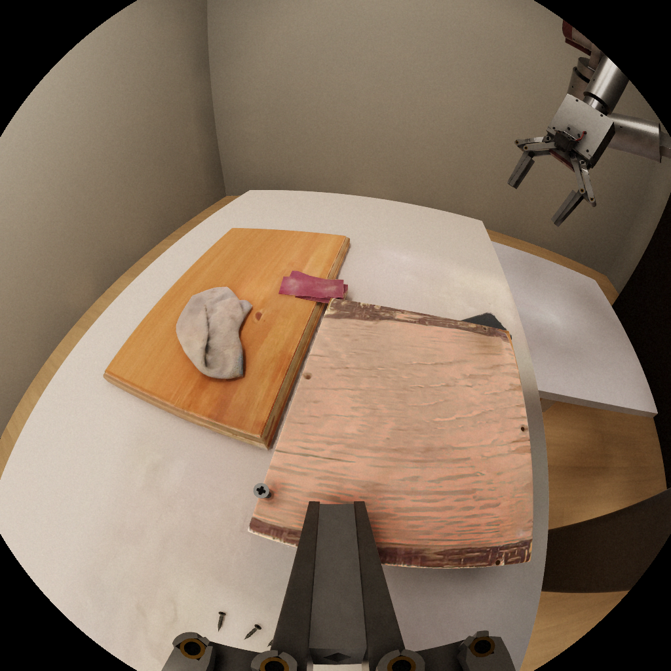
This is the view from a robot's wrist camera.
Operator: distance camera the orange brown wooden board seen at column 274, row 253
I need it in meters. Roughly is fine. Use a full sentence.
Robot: The camera sees the orange brown wooden board seen at column 274, row 253 at a depth of 0.48 m.
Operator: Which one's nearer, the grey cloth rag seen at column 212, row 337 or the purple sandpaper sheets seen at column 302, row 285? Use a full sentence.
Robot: Checking the grey cloth rag seen at column 212, row 337 against the purple sandpaper sheets seen at column 302, row 285, the one with less depth is the grey cloth rag.
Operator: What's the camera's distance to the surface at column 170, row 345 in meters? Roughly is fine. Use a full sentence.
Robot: The z-distance from the camera to the surface at column 170, row 345 is 0.33 m.
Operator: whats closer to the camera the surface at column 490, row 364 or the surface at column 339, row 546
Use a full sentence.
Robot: Between the surface at column 339, row 546 and the surface at column 490, row 364, the nearer to the camera turns out to be the surface at column 339, row 546.
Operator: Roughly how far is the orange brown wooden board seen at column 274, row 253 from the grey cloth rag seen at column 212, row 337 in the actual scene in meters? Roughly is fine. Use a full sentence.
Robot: In the real scene, the orange brown wooden board seen at column 274, row 253 and the grey cloth rag seen at column 212, row 337 are separated by 0.23 m, point to point.
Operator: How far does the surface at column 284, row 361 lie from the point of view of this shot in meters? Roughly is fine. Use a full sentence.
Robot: Relative to the camera, the surface at column 284, row 361 sits at a depth of 0.32 m.
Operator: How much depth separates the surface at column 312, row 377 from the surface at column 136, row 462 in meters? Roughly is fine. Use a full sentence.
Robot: Along the optical axis, the surface at column 136, row 462 is offset behind the surface at column 312, row 377 by 0.08 m.
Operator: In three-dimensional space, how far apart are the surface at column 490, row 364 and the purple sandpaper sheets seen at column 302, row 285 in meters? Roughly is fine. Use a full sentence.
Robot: Measured in 3D, the distance from the surface at column 490, row 364 to the purple sandpaper sheets seen at column 302, row 285 is 0.31 m.
